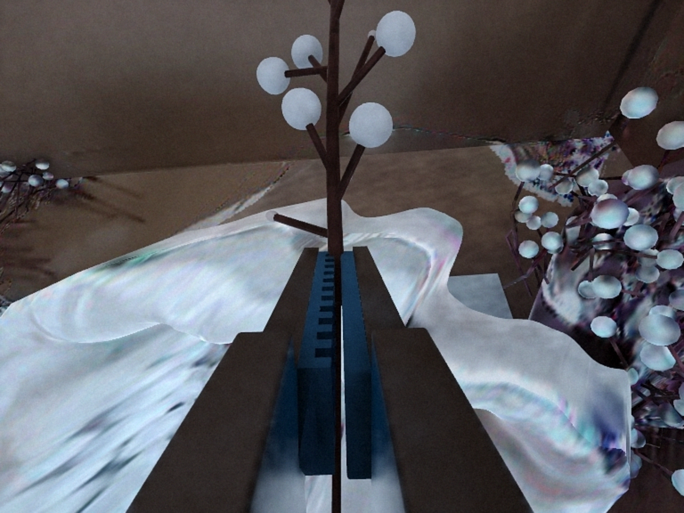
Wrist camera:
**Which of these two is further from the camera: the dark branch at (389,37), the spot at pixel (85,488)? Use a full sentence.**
Comparing how far the dark branch at (389,37) and the spot at pixel (85,488) are from the camera, the farther is the spot at pixel (85,488).

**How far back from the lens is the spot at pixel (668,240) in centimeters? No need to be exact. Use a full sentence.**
The distance from the camera to the spot at pixel (668,240) is 21 centimetres.

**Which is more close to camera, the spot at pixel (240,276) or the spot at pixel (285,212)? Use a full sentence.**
Of the two, the spot at pixel (240,276) and the spot at pixel (285,212), the one nearest the camera is the spot at pixel (240,276).

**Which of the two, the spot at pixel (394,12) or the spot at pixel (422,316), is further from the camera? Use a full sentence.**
Of the two, the spot at pixel (394,12) and the spot at pixel (422,316), the farther is the spot at pixel (422,316).

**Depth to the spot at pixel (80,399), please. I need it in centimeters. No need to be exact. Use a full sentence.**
The z-distance from the camera to the spot at pixel (80,399) is 17 centimetres.

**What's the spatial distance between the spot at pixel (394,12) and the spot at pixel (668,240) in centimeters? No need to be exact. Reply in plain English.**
Straight-line distance, the spot at pixel (394,12) to the spot at pixel (668,240): 23 centimetres.

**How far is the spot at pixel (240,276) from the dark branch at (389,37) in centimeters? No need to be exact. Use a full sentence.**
Taking depth into account, the spot at pixel (240,276) and the dark branch at (389,37) are 11 centimetres apart.

